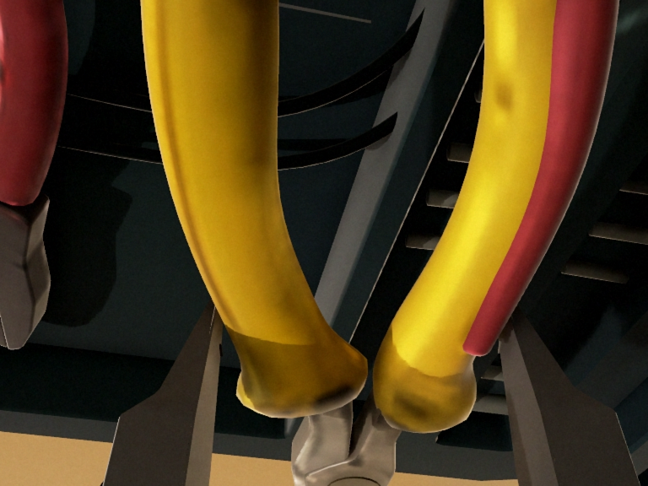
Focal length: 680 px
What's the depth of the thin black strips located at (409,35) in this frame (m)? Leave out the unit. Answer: 0.165
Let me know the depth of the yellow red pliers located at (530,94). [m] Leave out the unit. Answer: 0.095
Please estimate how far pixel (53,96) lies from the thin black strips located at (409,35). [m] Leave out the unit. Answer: 0.088
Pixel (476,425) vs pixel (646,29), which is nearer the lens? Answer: pixel (646,29)
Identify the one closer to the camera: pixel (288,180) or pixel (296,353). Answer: pixel (296,353)
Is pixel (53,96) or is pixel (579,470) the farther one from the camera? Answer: pixel (53,96)
